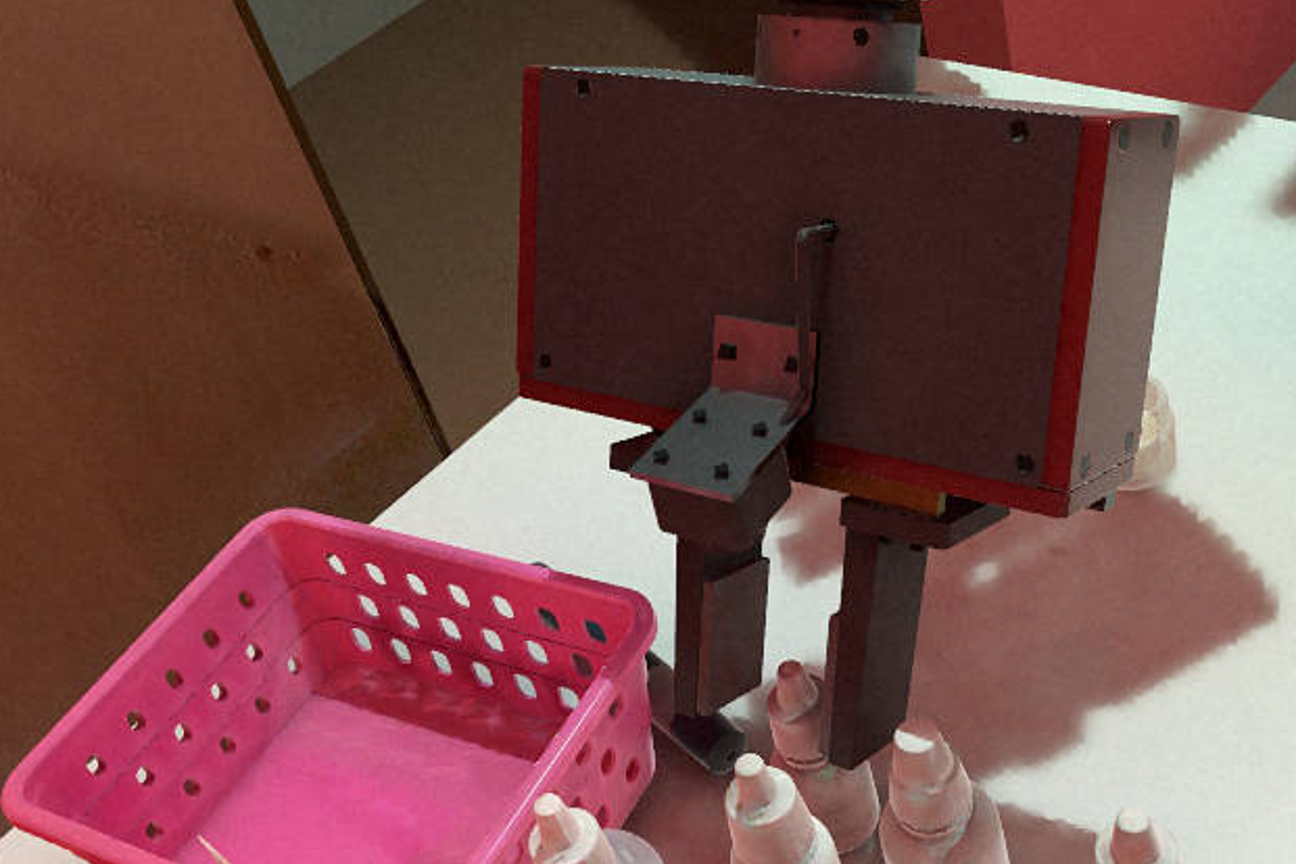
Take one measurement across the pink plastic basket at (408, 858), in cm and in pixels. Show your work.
Physical span ≈ 16.0 cm
Edges: (94, 685), (627, 814)
Span in pixels = √((627 − 94)² + (814 − 685)²) = 548 px
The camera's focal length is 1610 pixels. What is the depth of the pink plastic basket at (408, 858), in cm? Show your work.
Depth = focal length × physical span ÷ span in pixels = 1610 × 16.0 ÷ 548 = 47.0 cm
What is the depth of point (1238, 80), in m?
1.97
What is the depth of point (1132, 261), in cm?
34.1
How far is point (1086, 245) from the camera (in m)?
0.32
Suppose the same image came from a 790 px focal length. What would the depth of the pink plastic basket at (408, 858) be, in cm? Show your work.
Depth = focal length × physical span ÷ span in pixels = 790 × 16.0 ÷ 548 = 23.1 cm
